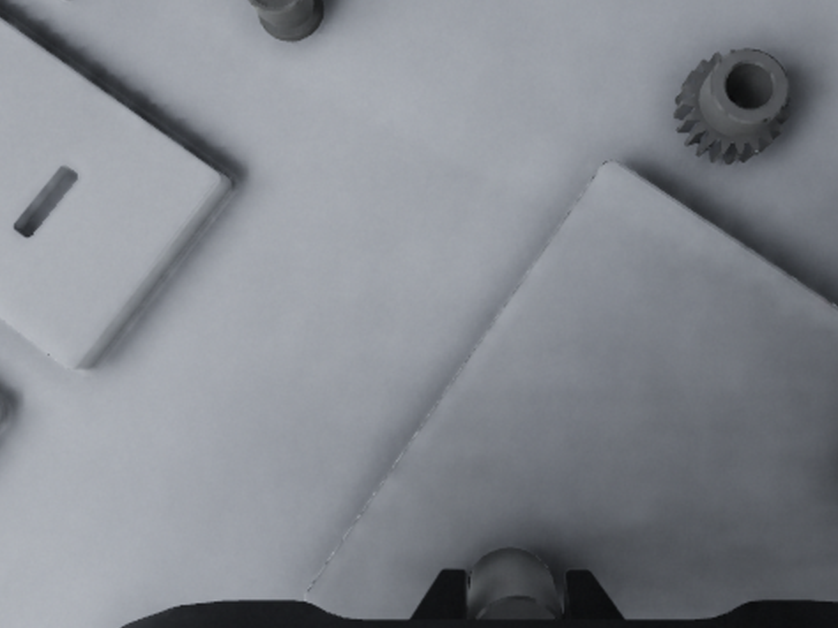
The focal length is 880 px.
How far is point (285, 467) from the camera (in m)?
0.181
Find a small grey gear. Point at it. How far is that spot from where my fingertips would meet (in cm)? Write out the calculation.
Where the fingertips would meet: at (506, 595), depth ≈ 14.3 cm
Small grey gear: at (746, 75), depth ≈ 18.3 cm
Forward = object depth - fingertip depth = 18.3 - 14.3 = 4.0 cm
Right of the fingertips ≈ 5.0 cm
Down from the fingertips ≈ -9.0 cm
Distance = sqrt(forward^2 + right^2 + down^2) = sqrt(4.0^2 + 5.0^2 + (-9.0)^2) = 11.0 cm
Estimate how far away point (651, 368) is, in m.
0.172
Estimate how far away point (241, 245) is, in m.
0.190
